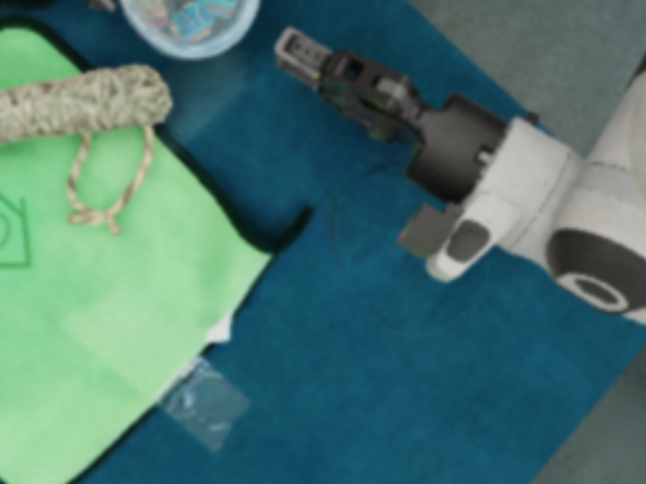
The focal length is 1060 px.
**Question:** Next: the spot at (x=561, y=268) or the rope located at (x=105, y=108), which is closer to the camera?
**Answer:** the spot at (x=561, y=268)

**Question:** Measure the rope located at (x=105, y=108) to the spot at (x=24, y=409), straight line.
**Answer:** around 10 inches

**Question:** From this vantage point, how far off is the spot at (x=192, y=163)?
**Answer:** around 34 inches

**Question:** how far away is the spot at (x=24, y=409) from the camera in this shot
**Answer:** around 33 inches

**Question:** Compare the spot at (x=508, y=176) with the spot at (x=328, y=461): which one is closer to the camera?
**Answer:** the spot at (x=508, y=176)

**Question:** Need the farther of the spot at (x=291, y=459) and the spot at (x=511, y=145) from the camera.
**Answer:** the spot at (x=291, y=459)

